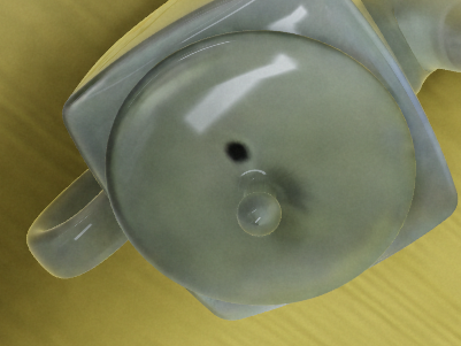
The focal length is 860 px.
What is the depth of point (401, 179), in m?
0.157
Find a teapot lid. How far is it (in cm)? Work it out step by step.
Location: (222, 191)
Edges: (104, 167), (415, 167)
Size in pixels = 415 - 104 = 311 px
Actual size ~ 5.6 cm
Distance from the camera = focal length * actual size / size in pixels = 860 * 5.6 / 311 = 15.5 cm
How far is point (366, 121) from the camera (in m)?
0.151
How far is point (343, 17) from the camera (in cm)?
15.2
